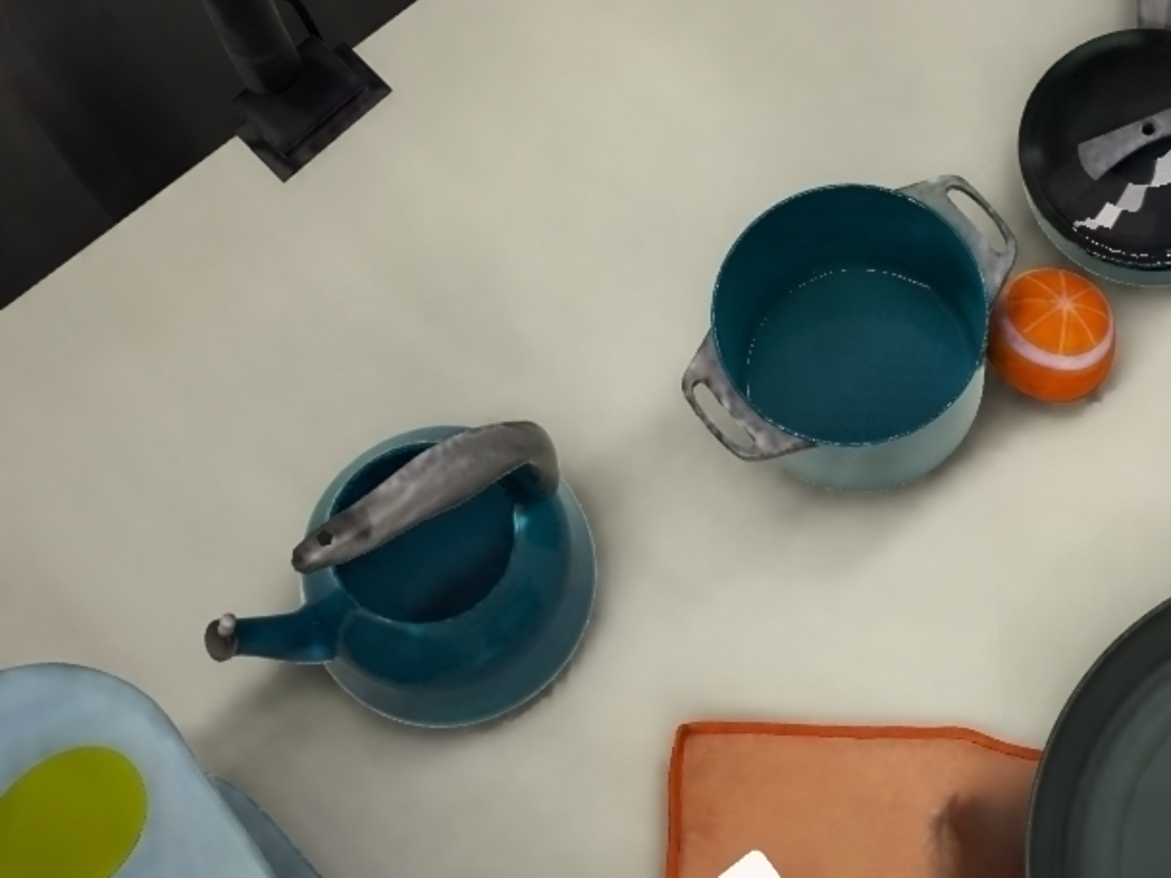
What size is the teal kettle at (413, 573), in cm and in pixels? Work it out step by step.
Real size ≈ 12.0 cm
Edges: (321, 495), (545, 685)
Size in the image = √((545 − 321)² + (685 − 495)²) = 294 px
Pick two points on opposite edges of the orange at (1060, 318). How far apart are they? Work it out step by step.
Real size ≈ 5.5 cm
Edges: (1024, 392), (1081, 277)
Size in the image = √((1081 − 1024)² + (392 − 277)²) = 128 px
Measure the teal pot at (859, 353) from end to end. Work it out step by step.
Real size ≈ 12.9 cm
Edges: (802, 479), (896, 188)
Size in the image = √((896 − 802)² + (479 − 188)²) = 306 px
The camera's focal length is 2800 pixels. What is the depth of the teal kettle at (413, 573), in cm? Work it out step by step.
Depth = focal length × real size ÷ size in the image = 2800 × 12.0 ÷ 294 = 114.3 cm
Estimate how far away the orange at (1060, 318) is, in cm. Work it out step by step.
Depth = focal length × real size ÷ size in the image = 2800 × 5.5 ÷ 128 = 120.3 cm
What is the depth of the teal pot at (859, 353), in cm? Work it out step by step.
Depth = focal length × real size ÷ size in the image = 2800 × 12.9 ÷ 306 = 118.0 cm
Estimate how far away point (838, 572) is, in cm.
118.6
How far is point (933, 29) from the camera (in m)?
1.27
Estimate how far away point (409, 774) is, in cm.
115.6
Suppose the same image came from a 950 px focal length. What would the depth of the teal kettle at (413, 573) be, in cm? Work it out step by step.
Depth = focal length × real size ÷ size in the image = 950 × 12.0 ÷ 294 = 38.8 cm
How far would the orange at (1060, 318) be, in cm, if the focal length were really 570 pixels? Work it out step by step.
Depth = focal length × real size ÷ size in the image = 570 × 5.5 ÷ 128 = 24.5 cm
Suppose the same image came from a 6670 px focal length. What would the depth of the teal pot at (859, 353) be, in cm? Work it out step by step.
Depth = focal length × real size ÷ size in the image = 6670 × 12.9 ÷ 306 = 281.2 cm
